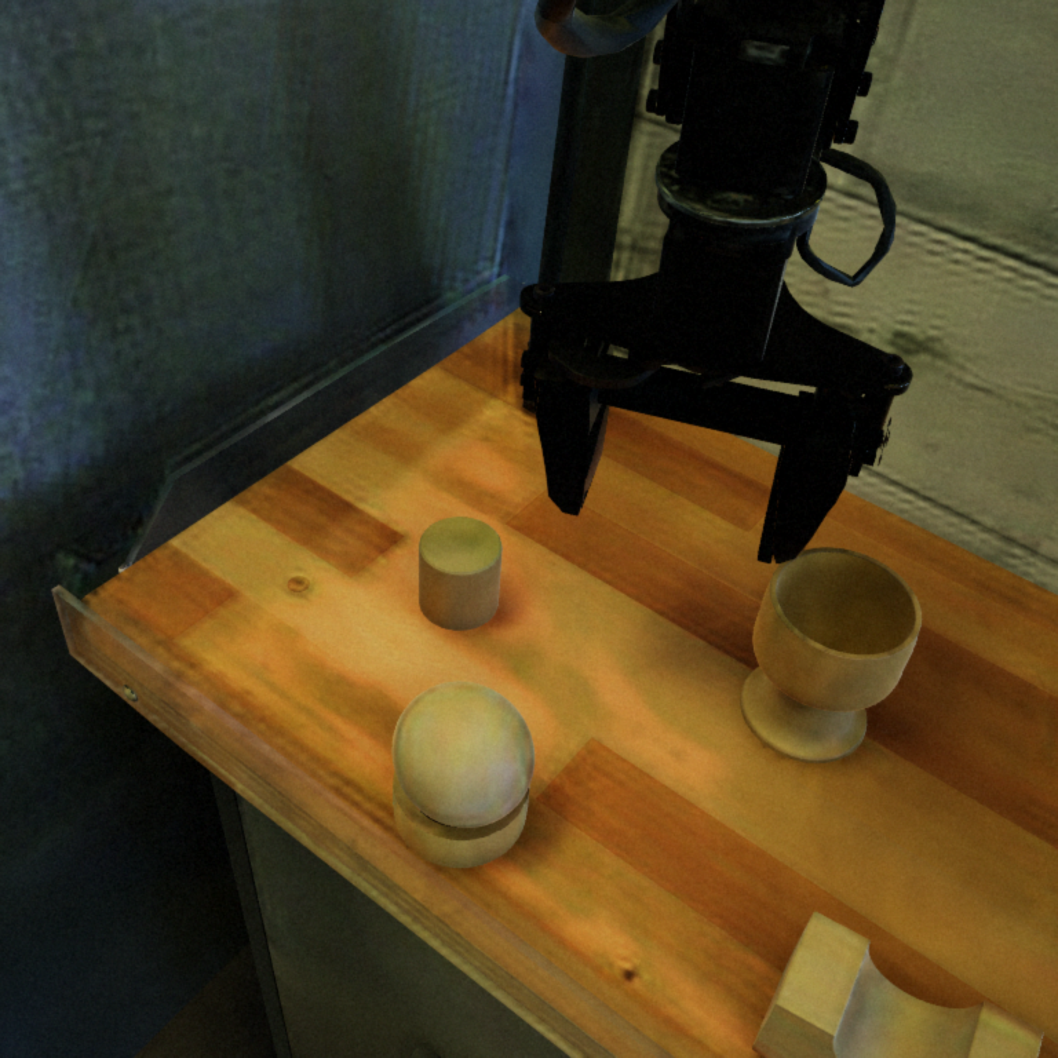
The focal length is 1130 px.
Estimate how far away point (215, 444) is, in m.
0.52
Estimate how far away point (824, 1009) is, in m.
0.28
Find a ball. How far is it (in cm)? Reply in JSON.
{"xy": [463, 755], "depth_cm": 30.6}
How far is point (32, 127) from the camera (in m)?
0.39
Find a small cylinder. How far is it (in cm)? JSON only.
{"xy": [474, 580], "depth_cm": 38.0}
